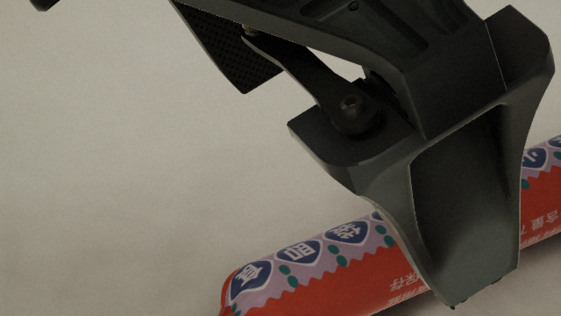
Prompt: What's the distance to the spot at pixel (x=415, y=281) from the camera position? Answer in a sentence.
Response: I'd estimate 601 mm.

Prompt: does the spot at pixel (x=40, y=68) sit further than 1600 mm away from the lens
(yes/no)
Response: no

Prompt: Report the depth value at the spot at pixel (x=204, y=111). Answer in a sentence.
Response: The camera is 706 mm from the spot at pixel (x=204, y=111).

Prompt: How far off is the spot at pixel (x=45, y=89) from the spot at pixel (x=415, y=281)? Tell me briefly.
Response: roughly 180 mm

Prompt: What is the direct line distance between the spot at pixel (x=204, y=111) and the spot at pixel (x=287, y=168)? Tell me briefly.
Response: approx 46 mm

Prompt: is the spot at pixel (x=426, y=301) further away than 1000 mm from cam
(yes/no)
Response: no

